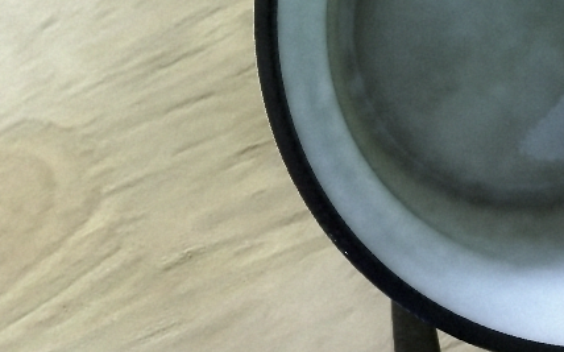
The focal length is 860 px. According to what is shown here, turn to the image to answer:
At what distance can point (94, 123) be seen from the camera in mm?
208

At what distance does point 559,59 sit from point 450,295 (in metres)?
0.084

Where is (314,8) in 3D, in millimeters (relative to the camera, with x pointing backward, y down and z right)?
(-122, -24, 5)

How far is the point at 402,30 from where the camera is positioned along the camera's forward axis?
187 millimetres

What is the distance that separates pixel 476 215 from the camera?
177mm

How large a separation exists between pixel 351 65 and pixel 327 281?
54 millimetres

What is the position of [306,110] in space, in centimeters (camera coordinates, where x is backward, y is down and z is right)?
(-11.9, -0.9, 0.3)

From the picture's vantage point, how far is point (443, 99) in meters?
0.188

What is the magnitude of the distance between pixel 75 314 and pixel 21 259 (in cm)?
1.9

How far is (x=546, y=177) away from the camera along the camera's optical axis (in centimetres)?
18.8

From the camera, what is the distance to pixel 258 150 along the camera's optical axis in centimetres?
20.5

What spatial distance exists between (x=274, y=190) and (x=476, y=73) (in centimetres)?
5.5

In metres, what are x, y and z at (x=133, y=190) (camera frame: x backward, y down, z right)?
(-0.209, 0.003, -0.035)

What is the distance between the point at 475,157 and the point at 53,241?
0.336 feet

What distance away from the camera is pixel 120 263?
21.3 centimetres

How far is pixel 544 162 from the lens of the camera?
188 millimetres

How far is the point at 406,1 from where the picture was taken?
186 millimetres

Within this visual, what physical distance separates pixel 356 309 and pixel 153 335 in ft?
0.164
